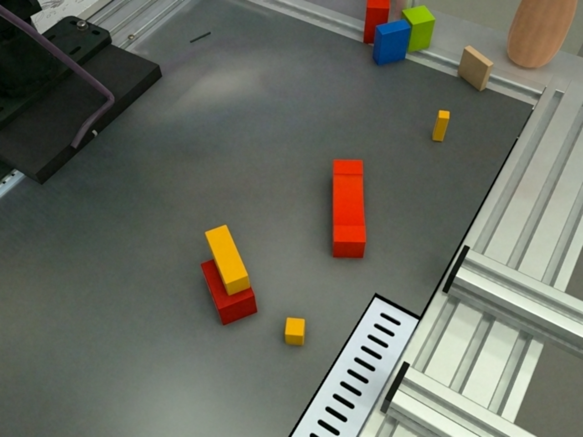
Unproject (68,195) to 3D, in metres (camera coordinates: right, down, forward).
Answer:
(-0.211, -0.021, 0.510)

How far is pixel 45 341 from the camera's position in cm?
42.7

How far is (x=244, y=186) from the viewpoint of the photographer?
0.510 meters

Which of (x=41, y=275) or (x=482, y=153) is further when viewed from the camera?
(x=482, y=153)

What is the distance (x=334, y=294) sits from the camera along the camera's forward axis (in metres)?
0.444

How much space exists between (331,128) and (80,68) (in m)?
0.247

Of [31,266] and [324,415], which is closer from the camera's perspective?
[324,415]

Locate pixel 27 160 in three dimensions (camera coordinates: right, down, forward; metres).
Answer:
(-0.253, -0.056, 0.515)

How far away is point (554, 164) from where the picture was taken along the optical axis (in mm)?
520

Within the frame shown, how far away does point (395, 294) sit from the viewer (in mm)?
442

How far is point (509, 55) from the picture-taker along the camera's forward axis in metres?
0.598

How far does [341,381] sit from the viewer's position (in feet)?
1.389

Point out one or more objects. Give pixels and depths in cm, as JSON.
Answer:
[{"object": "red toy block", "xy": [231, 303], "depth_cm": 40.7}, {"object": "small yellow toy block", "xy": [296, 338], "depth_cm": 40.8}, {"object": "wooden toy block", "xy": [471, 58], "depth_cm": 56.2}, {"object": "blue toy block", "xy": [394, 48], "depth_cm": 58.8}, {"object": "red toy arch", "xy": [343, 175], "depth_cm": 48.3}]

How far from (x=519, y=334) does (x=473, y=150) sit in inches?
7.49

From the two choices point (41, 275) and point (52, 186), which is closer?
point (41, 275)

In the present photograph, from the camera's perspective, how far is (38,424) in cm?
39.1

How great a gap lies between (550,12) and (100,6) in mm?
538
